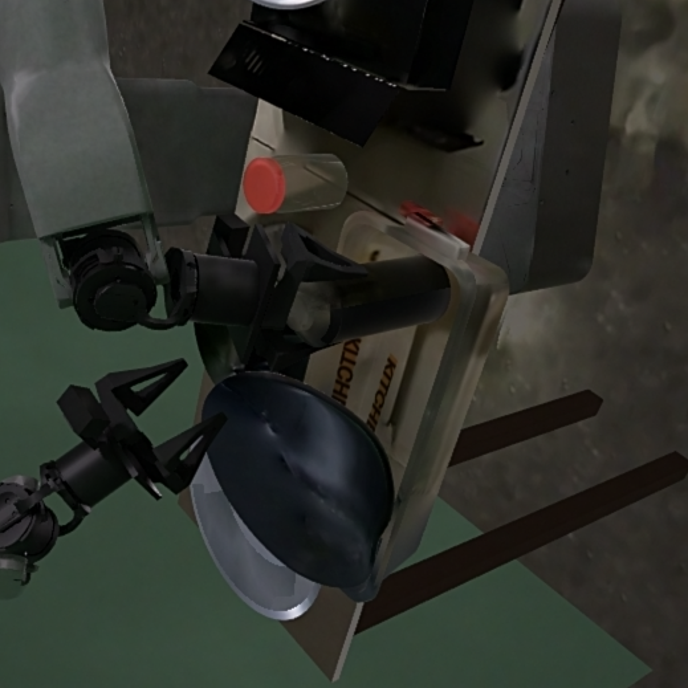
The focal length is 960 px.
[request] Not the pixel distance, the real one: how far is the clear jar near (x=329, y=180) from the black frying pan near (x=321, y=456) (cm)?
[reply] 28.7 cm
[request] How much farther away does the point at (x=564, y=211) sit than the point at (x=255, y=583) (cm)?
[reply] 41.9 cm
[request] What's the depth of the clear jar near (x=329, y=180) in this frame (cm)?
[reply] 100.3 cm
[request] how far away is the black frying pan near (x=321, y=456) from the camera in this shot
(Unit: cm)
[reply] 100.5 cm
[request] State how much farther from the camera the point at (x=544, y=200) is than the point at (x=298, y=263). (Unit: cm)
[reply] 84.0 cm
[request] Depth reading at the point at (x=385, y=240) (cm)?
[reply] 95.1 cm
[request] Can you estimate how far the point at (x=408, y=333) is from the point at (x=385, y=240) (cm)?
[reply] 10.3 cm
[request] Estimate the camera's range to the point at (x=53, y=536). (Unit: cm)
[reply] 89.6 cm
